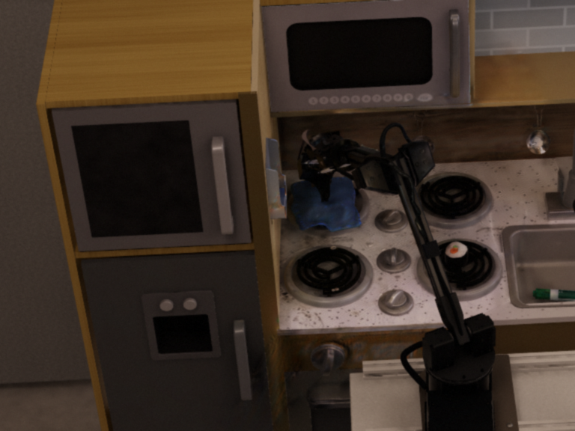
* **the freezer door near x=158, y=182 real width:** 25 cm
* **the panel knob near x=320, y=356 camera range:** 272 cm
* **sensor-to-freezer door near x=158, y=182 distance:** 249 cm
